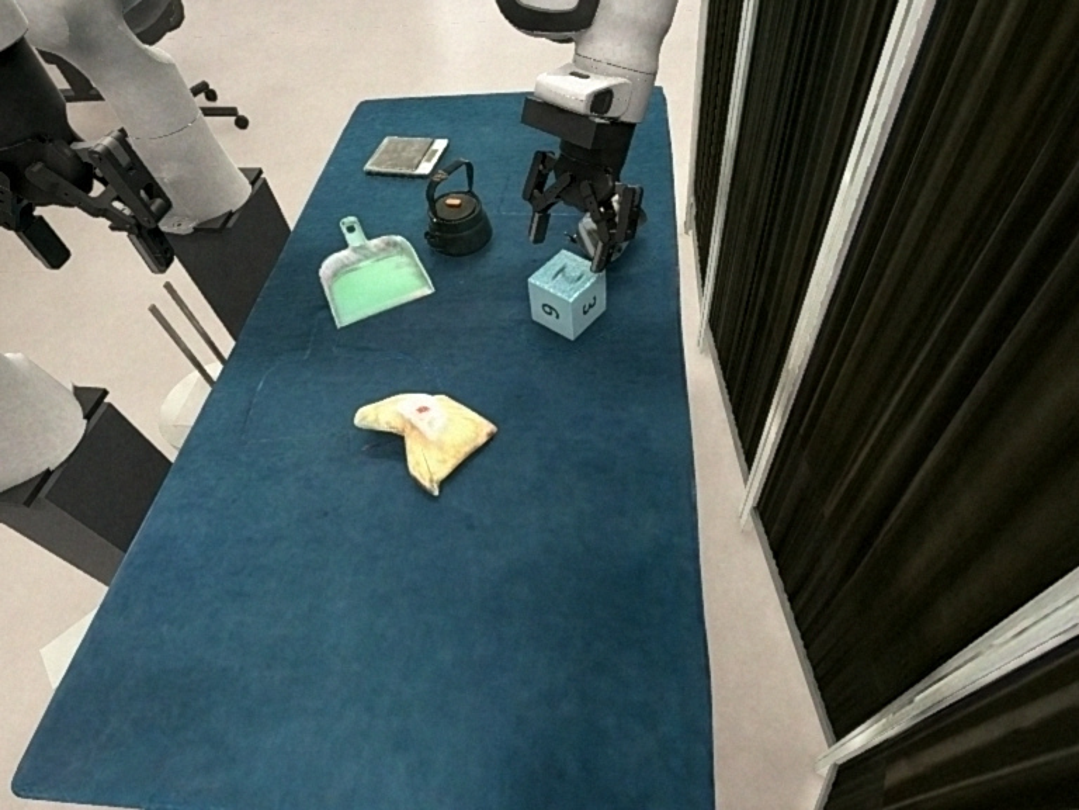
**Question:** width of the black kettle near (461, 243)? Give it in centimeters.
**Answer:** 7.9

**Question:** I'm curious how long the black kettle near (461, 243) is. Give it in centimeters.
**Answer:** 11.8

